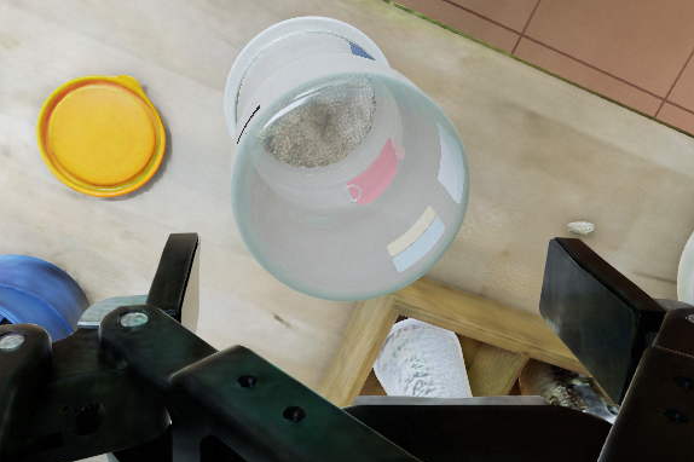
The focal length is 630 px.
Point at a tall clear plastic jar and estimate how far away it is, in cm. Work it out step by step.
Pixel: (331, 166)
Edges: (237, 112), (449, 246)
Apparent size = sqrt((449 - 237)**2 + (246 - 112)**2) = 251 px
Physical size ~ 8.9 cm
Distance from the camera = focal length * physical size / apparent size = 630 * 8.9 / 251 = 22.3 cm
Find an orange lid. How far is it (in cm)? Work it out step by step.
Pixel: (113, 148)
Edges: (36, 136), (165, 136)
Apparent size = 165 - 36 = 129 px
Physical size ~ 8.0 cm
Distance from the camera = focal length * physical size / apparent size = 630 * 8.0 / 129 = 39.1 cm
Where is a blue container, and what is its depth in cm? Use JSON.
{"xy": [65, 293], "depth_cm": 40.8}
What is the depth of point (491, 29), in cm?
130.7
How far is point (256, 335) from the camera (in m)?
0.453
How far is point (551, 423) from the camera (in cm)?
8.9
